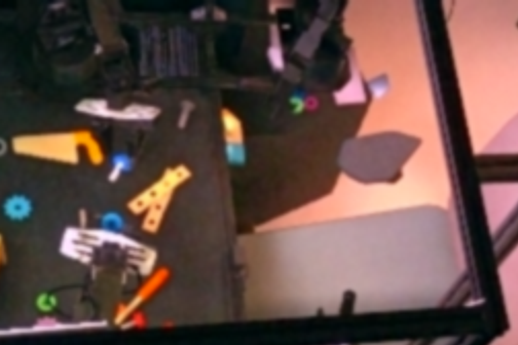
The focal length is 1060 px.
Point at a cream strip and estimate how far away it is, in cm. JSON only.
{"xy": [146, 196], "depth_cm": 222.4}
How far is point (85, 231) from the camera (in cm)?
172.2
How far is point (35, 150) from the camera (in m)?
2.207
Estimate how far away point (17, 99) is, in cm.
224.7
